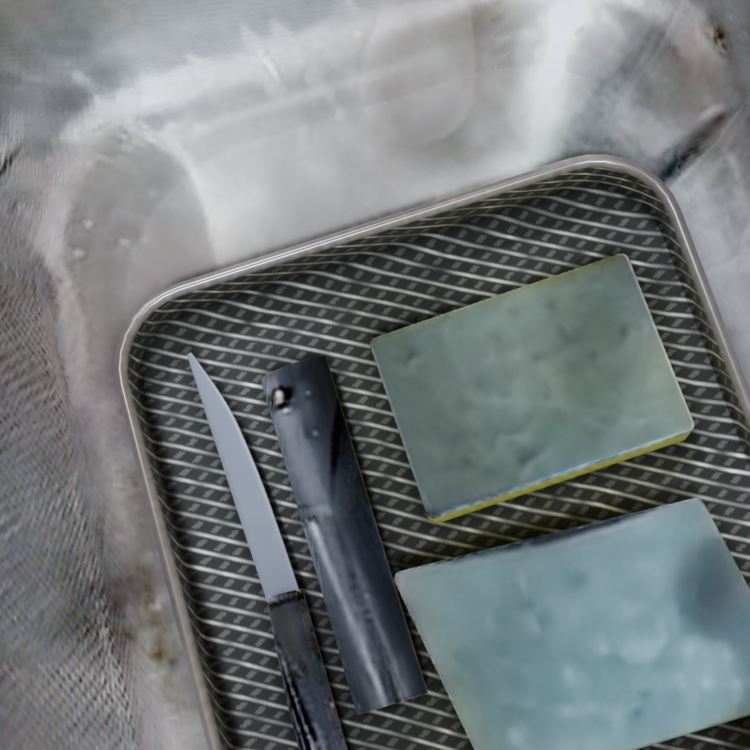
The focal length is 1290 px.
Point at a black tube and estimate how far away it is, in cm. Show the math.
Location: (289, 395)
Edge pixels: (289, 364), (392, 704)
Size in the image = sqrt((392 - 289)^2 + (704 - 364)^2) = 355 px
Real size: about 13.3 cm
Depth = focal length * real size / size in the image = 1290 * 13.3 / 355 = 48.3 cm
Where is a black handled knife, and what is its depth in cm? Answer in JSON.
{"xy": [321, 711], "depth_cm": 47.1}
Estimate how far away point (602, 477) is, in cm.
49.2
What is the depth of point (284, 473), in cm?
50.5
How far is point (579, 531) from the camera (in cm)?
46.6
